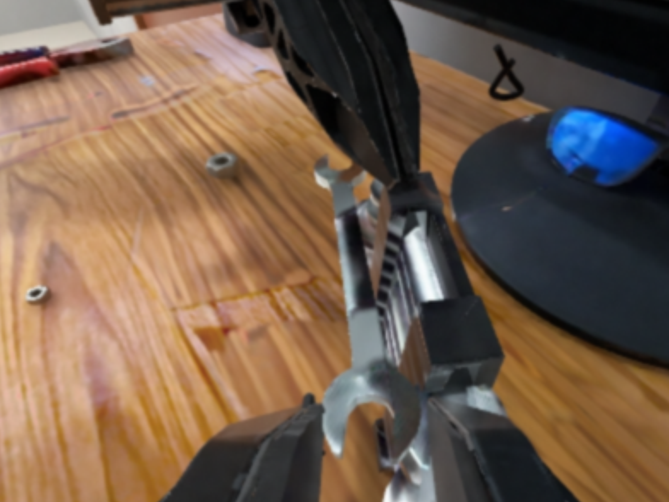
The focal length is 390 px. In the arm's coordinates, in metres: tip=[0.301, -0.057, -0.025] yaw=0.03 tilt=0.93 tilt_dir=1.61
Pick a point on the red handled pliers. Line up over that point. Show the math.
Red handled pliers: at (40, 62)
Going straight down, the gripper lands at: (375, 492)
Error right in the image ≈ -0.291 m
Error up in the image ≈ 0.332 m
Image right, in the arm's axes = (cos(yaw), sin(yaw)) = (cos(0.03), sin(0.03)) = (1.000, 0.030)
Image up, in the arm's axes = (-sin(yaw), cos(yaw)) = (-0.030, 1.000)
Move = error right × image right + error up × image up = -0.291 × (1.000, 0.030) + 0.332 × (-0.030, 1.000) = (-0.301, 0.323) m
Goal = tip + move = (0.301, -0.057) + (-0.301, 0.323) = (0.000, 0.266) m
Length of the move = √((-0.301)² + 0.323²) = 0.442 m
Lined up already (within 0.02 m)? 0.442 ≥ 0.02, so no
